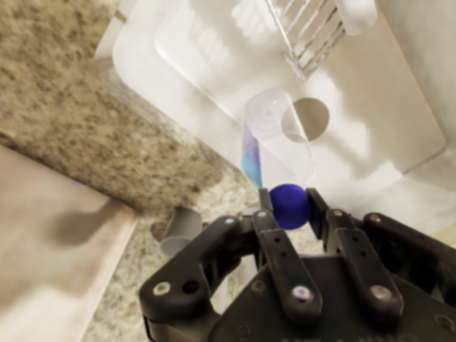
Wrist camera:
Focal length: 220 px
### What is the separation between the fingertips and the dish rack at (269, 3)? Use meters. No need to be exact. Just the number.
0.20

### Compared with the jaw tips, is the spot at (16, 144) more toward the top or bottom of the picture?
top

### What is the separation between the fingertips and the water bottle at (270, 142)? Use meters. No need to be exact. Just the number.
0.05

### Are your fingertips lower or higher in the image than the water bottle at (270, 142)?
lower

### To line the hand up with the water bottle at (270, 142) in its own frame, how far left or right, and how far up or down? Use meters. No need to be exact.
left: 0.01, up: 0.04

